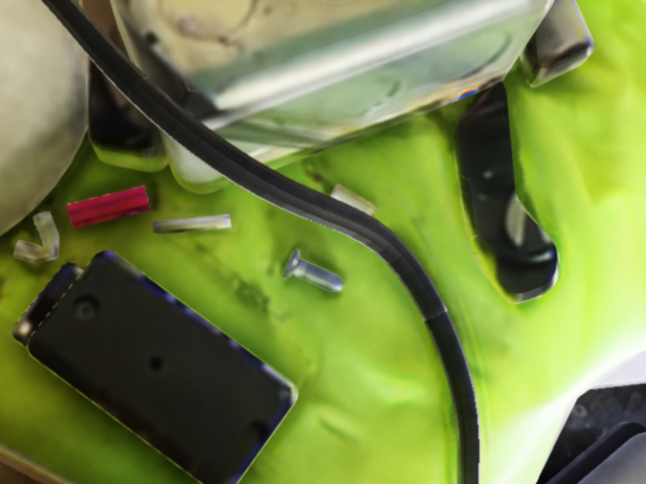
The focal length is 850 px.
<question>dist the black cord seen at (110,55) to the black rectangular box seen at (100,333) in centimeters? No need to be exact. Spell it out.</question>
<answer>six centimetres</answer>
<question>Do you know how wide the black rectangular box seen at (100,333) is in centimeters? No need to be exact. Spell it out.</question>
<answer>three centimetres</answer>
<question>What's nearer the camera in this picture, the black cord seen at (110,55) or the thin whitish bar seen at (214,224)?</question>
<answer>the black cord</answer>
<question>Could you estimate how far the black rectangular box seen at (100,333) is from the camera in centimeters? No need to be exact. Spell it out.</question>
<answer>twenty centimetres</answer>
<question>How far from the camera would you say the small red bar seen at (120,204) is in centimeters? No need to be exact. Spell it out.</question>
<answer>twenty-two centimetres</answer>
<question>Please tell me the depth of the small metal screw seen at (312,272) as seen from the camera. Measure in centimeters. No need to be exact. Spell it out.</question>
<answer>twenty-two centimetres</answer>
